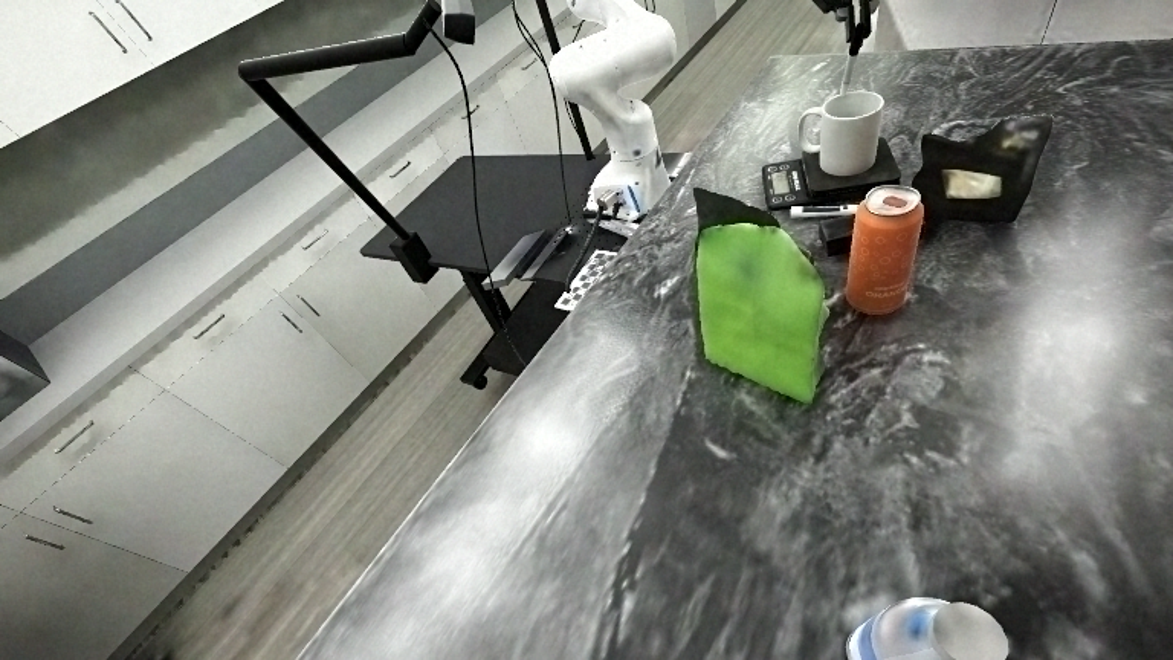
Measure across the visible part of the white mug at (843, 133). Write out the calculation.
True span ≈ 12.3 cm
Edge pixels: (797, 133), (879, 133)
Apparent span = 879 − 797 = 82 px
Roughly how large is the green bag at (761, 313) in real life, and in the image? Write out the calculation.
True span ≈ 14.9 cm
Edge pixels: (699, 313), (829, 313)
Apparent span = 829 − 699 = 130 px
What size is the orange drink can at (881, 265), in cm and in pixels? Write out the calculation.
True span ≈ 15.8 cm
Edge pixels: (875, 314), (893, 184)
Apparent span = √((893 − 875)² + (314 − 184)²) = 131 px
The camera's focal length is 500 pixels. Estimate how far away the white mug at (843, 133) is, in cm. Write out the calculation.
Distance from the camera = focal length × true span ÷ apparent span = 500 × 12.3 ÷ 82 = 75.0 cm
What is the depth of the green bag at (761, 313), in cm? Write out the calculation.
Distance from the camera = focal length × true span ÷ apparent span = 500 × 14.9 ÷ 130 = 57.3 cm
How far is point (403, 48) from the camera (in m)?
0.627
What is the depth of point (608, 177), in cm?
119.0
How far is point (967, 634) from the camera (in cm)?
25.3
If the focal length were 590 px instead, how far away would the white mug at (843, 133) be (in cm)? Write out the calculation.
Distance from the camera = focal length × true span ÷ apparent span = 590 × 12.3 ÷ 82 = 88.5 cm
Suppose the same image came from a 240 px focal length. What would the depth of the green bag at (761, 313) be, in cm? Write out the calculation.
Distance from the camera = focal length × true span ÷ apparent span = 240 × 14.9 ÷ 130 = 27.5 cm
